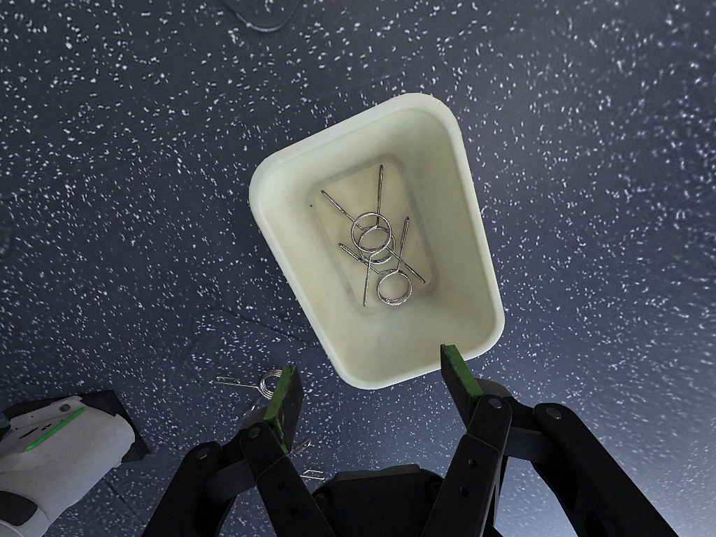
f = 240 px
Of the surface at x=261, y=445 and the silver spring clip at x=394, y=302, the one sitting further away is the silver spring clip at x=394, y=302.
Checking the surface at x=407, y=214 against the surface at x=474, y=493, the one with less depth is the surface at x=474, y=493.
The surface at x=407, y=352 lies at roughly 31 centimeters from the camera.
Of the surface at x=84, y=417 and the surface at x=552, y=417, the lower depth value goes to the surface at x=552, y=417.
